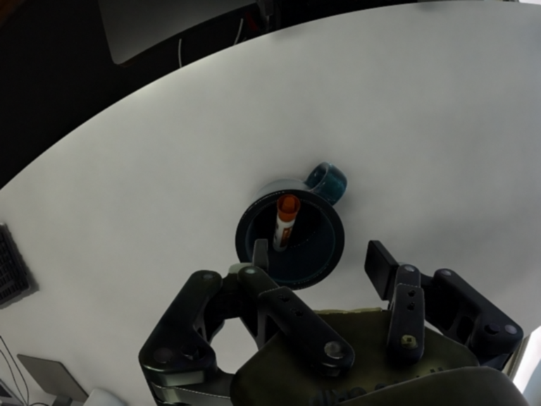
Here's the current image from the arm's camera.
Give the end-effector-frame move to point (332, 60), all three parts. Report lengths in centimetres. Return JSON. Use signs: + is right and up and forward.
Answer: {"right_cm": 4.5, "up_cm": 16.1, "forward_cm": 16.7}
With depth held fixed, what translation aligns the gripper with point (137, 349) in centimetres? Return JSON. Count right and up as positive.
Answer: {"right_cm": -27.8, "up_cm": -30.1}
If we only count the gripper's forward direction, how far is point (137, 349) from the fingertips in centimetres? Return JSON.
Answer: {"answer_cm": 16.7}
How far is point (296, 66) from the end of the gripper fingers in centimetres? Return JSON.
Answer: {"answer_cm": 22.6}
